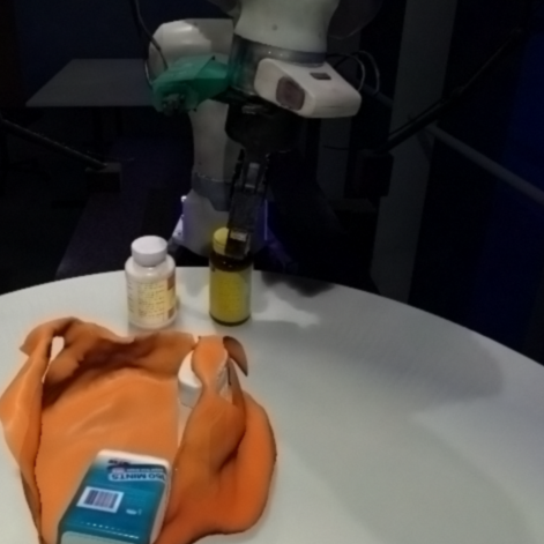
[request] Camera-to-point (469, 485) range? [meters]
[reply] 0.492
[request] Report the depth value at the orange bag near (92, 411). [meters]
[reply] 0.492
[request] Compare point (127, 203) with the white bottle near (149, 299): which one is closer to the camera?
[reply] white bottle near (149, 299)
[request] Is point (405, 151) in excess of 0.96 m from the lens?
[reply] yep
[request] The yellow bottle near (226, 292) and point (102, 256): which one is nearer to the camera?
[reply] yellow bottle near (226, 292)
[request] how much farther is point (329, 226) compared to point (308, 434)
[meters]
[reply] 0.628
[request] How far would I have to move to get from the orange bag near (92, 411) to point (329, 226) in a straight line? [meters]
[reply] 0.743
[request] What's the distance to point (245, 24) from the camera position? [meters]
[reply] 0.441
